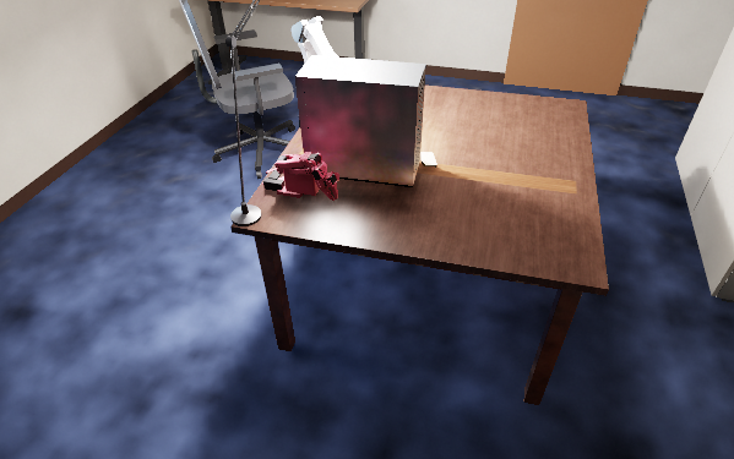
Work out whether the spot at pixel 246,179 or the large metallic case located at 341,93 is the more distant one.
the spot at pixel 246,179
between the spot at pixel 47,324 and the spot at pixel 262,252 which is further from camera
the spot at pixel 47,324
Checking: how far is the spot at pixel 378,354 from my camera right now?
7.3 ft
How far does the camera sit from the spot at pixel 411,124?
5.6 ft
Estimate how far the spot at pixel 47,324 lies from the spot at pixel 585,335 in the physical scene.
8.0 ft
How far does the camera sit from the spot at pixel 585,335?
7.5 ft
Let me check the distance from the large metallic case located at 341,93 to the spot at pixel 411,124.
0.8 ft
